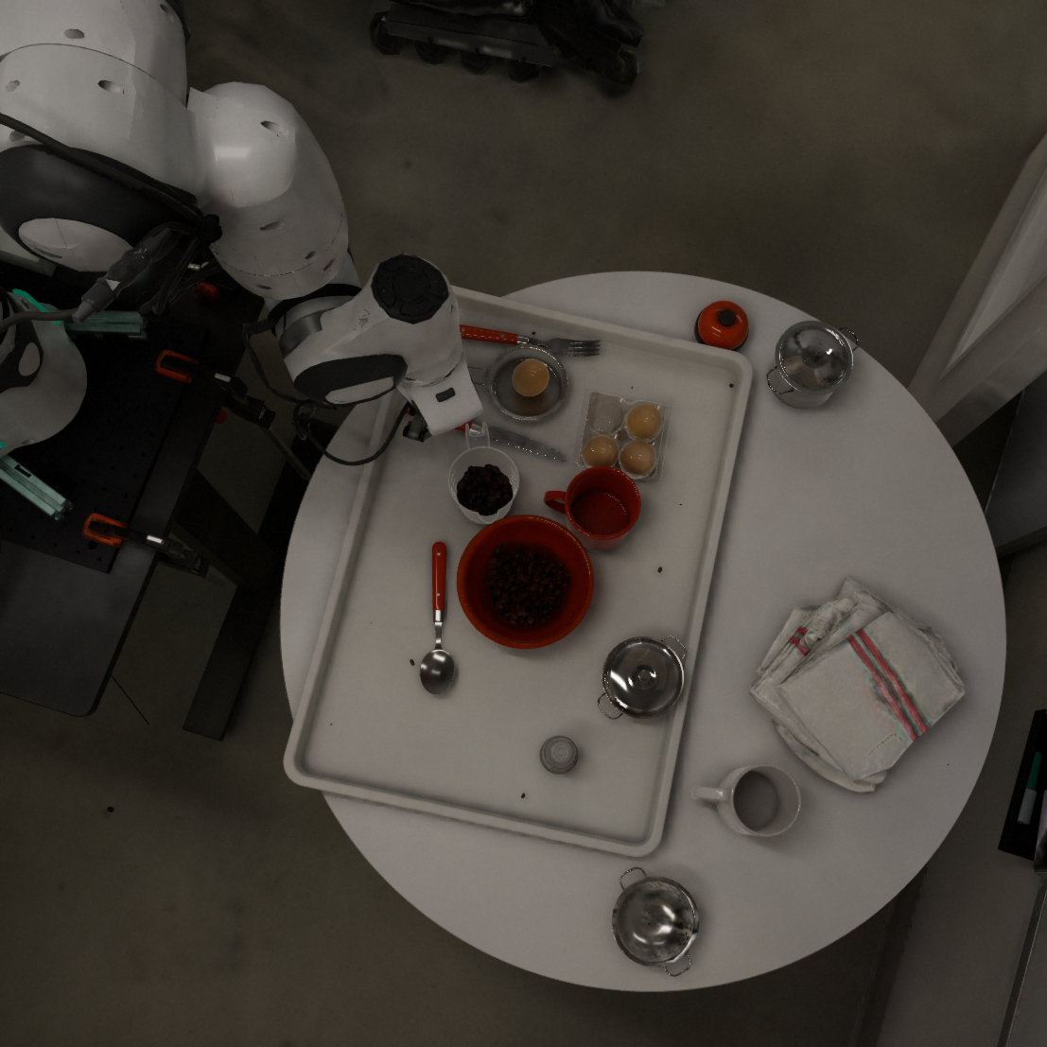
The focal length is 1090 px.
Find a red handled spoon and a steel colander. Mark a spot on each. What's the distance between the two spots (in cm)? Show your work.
Red handled spoon: pixel (432, 676), depth: about 131.1 cm
Steel colander: pixel (637, 902), depth: about 128.5 cm
Difference across the image: about 36.1 cm
Depth difference = 131.1 - 128.5 = 2.6 cm
Straight-line distance = sqrt(difference across the image^2 + depth difference^2) = sqrt(36.1^2 + 2.6^2) = 36.2 cm
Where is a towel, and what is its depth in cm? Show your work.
Position in the image: (879, 673)
Edges: (824, 637), (922, 734)
Apparent size = sqrt((922 - 824)^2 + (734 - 637)^2) = 138 px
Actual size: about 16.3 cm
Distance from the camera = focal length * actual size / apparent size = 1090 * 16.3 / 138 = 128.7 cm
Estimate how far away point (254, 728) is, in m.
1.995
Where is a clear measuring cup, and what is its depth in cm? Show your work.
Position in the image: (458, 481)
Edges: (451, 495), (506, 455)
Apparent size = sqrt((506 - 451)^2 + (495 - 455)^2) = 68 px
Actual size: about 8.3 cm
Distance from the camera = focal length * actual size / apparent size = 1090 * 8.3 / 68 = 133.0 cm
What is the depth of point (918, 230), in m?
2.299
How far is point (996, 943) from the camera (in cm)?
160.9
